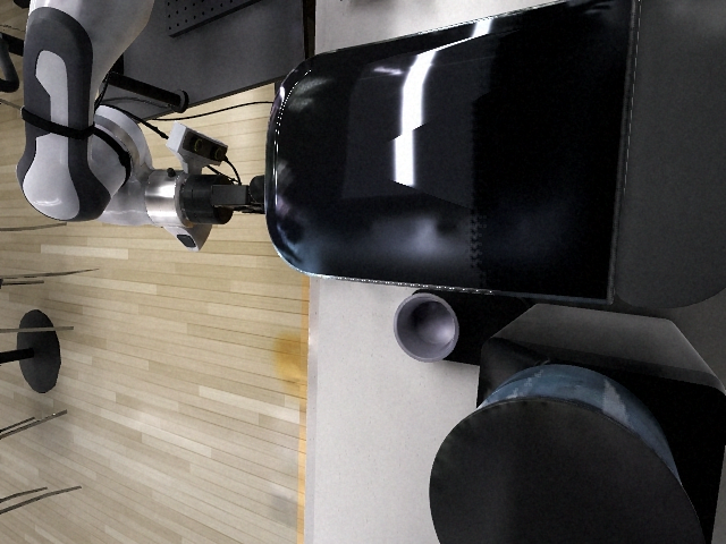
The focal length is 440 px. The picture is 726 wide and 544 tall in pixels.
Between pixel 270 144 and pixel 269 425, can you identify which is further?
pixel 269 425

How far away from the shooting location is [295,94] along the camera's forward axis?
1.068 feet

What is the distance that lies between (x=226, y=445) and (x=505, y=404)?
207.7 cm

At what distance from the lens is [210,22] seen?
886mm

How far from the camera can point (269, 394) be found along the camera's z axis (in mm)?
1879

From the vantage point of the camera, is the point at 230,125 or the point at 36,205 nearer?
the point at 36,205

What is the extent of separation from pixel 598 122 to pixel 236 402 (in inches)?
78.49

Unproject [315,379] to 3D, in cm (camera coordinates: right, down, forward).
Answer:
(-7.5, 17.1, 70.2)

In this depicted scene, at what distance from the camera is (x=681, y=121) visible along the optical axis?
0.711 ft

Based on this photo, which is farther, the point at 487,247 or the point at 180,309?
the point at 180,309

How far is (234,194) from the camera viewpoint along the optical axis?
0.584 metres

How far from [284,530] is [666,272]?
2045 mm

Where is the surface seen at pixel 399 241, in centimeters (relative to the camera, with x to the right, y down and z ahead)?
(2.4, -2.0, 28.8)

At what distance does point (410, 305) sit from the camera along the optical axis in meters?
0.559

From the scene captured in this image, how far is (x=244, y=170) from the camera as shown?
6.197ft

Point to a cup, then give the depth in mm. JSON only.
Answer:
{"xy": [430, 333], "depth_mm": 577}

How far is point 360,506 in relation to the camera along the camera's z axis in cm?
67.2

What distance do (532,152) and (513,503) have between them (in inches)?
7.16
